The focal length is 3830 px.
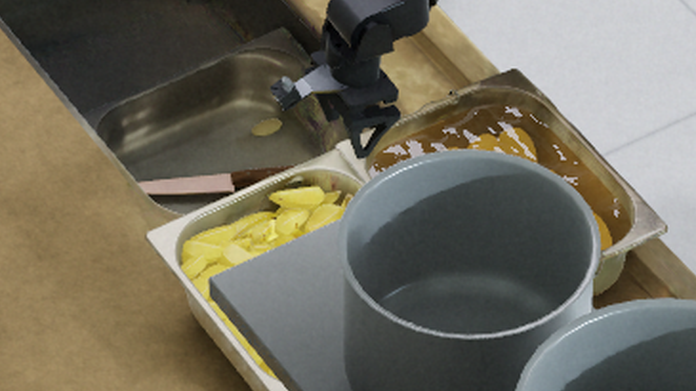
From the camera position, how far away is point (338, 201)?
179.48 inches

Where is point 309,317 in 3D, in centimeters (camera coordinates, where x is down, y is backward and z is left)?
(11.1, -349.7, 3.5)

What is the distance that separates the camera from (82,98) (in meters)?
5.026

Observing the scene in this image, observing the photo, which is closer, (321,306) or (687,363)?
(687,363)

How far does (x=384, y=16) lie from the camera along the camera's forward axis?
14.277 ft

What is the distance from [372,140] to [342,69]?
0.105 m

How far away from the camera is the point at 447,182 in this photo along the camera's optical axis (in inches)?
135.28

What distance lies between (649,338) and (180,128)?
1802 millimetres

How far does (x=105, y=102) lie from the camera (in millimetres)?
5021

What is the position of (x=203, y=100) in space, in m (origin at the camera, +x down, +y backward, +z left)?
(-0.123, -4.950, 0.187)

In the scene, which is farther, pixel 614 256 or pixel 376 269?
pixel 614 256

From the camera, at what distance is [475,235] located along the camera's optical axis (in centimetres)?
348.6

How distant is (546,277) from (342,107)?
3.169 feet

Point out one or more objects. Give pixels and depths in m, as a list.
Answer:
- potato wedge (286,197): 4.520 m

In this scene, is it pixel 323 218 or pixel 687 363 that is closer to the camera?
pixel 687 363

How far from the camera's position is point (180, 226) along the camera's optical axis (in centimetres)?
447.9

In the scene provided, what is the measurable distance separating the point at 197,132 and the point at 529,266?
153.1cm

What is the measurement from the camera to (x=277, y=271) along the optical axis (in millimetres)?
3538
